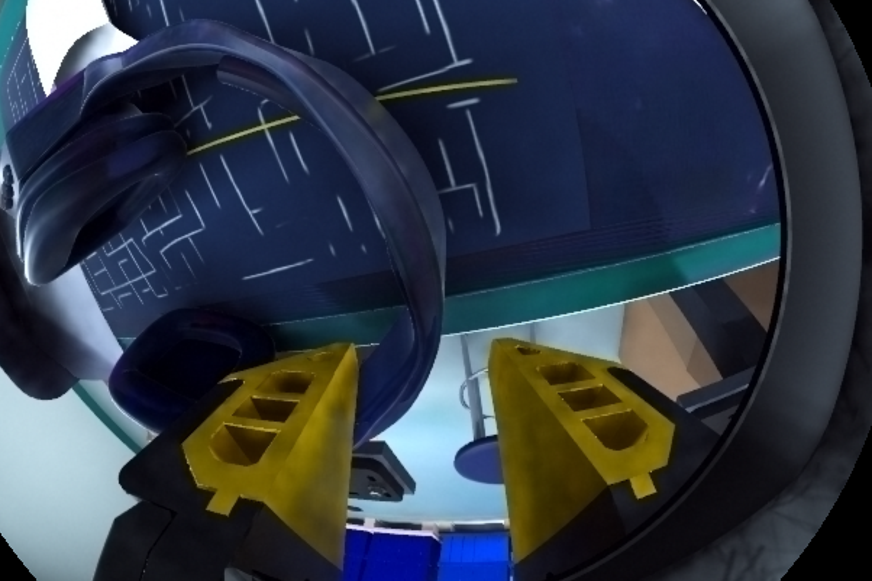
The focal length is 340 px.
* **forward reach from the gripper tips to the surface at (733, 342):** 6cm
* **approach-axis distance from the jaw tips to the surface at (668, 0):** 4cm
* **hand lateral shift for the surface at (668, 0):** 9cm right
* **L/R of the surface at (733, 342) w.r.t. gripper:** right
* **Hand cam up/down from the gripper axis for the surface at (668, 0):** up
